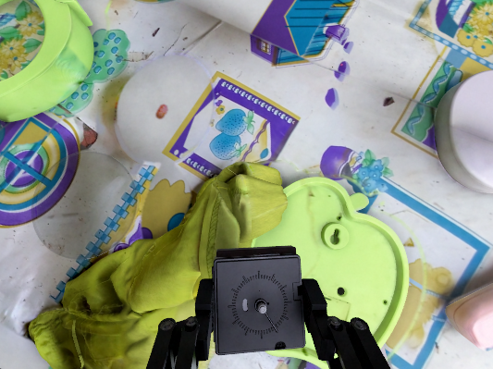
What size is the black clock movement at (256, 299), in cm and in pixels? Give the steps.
Actual size ≈ 4.6 cm
Opposite edges: (213, 302), (302, 296)
Size in pixels = sqrt((302 - 213)^2 + (302 - 296)^2) = 89 px
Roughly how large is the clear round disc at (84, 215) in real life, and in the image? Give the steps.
Actual size ≈ 12.2 cm
Opposite edges: (84, 151), (84, 258)
Size in pixels = 258 - 151 = 107 px
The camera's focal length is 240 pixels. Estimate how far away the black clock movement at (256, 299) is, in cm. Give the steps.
Depth = focal length * actual size / size in pixels = 240 * 4.6 / 89 = 12.4 cm
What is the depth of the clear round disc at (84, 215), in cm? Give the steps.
Depth = focal length * actual size / size in pixels = 240 * 12.2 / 107 = 27.4 cm
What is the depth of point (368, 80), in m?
0.271
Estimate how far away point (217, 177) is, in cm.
24.1
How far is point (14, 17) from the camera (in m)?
0.304
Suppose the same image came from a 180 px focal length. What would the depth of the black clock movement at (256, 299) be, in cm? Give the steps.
Depth = focal length * actual size / size in pixels = 180 * 4.6 / 89 = 9.3 cm
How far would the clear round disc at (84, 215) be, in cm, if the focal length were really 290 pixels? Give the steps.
Depth = focal length * actual size / size in pixels = 290 * 12.2 / 107 = 33.1 cm
